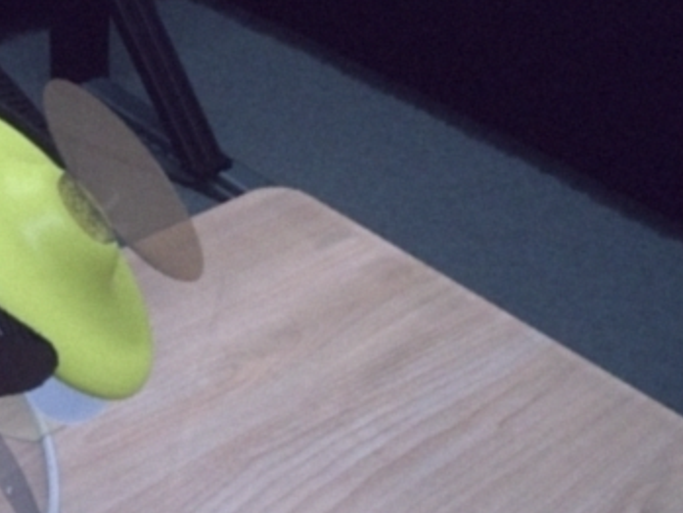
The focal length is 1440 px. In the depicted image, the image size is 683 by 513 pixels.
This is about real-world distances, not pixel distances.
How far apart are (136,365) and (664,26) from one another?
1.89 meters

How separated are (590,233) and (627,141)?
5.98 inches

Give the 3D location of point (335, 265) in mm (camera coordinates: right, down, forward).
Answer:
(-4, 6, 918)

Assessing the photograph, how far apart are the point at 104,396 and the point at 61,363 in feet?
0.06

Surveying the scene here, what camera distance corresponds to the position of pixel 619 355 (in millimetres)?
2022

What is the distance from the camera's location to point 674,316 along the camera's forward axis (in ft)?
6.93

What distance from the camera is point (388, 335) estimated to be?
0.86 meters

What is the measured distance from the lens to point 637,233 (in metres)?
2.29

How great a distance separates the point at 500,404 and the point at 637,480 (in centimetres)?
8.6

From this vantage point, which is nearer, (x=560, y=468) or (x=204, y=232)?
(x=560, y=468)

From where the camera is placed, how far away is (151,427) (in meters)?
0.77

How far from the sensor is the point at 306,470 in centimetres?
75.6

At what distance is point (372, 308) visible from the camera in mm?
883

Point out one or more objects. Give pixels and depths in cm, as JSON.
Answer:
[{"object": "yellow-green cat toy", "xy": [22, 247], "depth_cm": 33.0}]

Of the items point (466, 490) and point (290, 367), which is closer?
point (466, 490)

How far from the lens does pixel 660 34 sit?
2.14 m

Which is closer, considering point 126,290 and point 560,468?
point 126,290

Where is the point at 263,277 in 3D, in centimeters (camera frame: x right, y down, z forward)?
(-4.9, 1.3, 89.9)
